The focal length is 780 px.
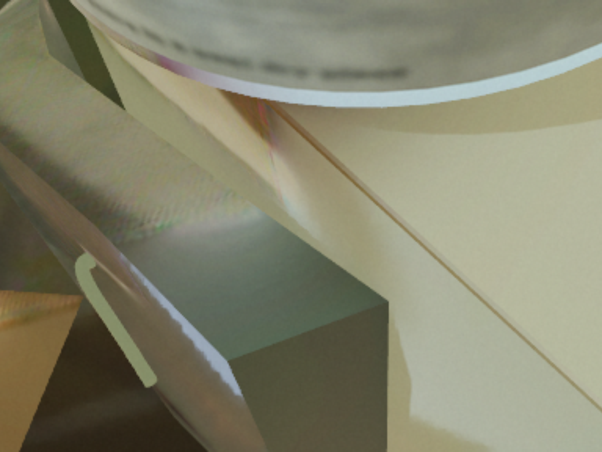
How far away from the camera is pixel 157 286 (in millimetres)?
327

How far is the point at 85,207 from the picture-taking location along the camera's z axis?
13.95 inches

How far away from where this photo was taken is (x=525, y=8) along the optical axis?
8.42 inches

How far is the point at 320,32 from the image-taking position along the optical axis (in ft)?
0.716

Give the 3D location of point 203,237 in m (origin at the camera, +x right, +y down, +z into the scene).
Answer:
(-0.043, 0.005, 0.338)

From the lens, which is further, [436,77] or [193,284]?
[193,284]

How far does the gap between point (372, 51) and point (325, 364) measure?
0.163m

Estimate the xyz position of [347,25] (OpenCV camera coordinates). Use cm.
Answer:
(1.3, -5.5, 21.5)

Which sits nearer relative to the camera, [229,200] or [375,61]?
[375,61]

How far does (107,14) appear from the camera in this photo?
25.8 centimetres

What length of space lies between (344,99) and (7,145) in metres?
0.214

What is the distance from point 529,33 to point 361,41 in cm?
4.8

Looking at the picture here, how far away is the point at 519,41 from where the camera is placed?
0.225m

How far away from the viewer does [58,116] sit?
0.390 meters

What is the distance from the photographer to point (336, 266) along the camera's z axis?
1.060 ft

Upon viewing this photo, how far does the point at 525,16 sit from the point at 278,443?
0.881 ft

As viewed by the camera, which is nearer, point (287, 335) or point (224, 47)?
point (224, 47)
